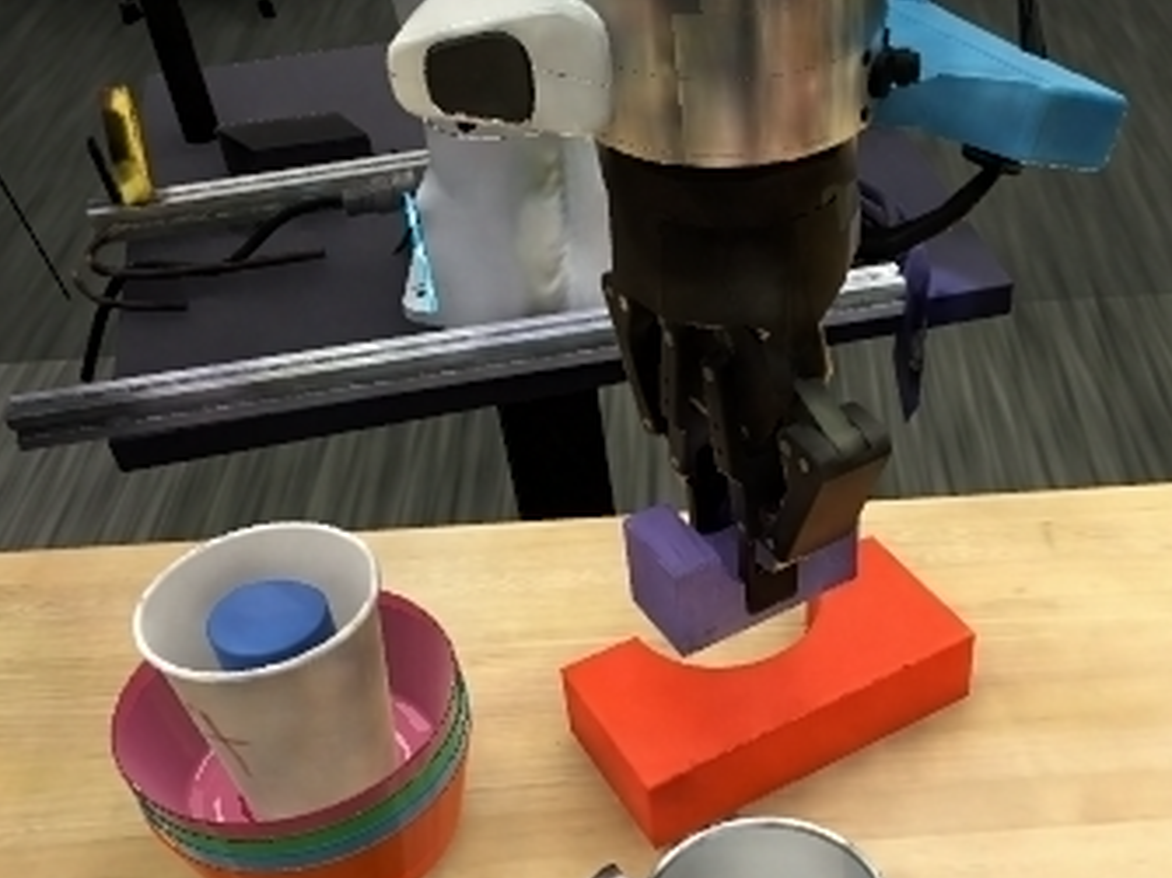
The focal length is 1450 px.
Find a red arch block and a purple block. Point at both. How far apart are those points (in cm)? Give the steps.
Red arch block: at (848, 666), depth ≈ 57.2 cm
Purple block: at (687, 585), depth ≈ 49.0 cm
Difference across the image ≈ 6.4 cm
Depth difference = 57.2 - 49.0 = 8.2 cm
Total distance = √(difference across the image² + depth difference²) = √(6.4² + 8.2²) = 10.4 cm
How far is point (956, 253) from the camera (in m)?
1.044
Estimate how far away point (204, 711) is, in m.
0.480
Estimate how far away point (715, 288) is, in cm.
40.9
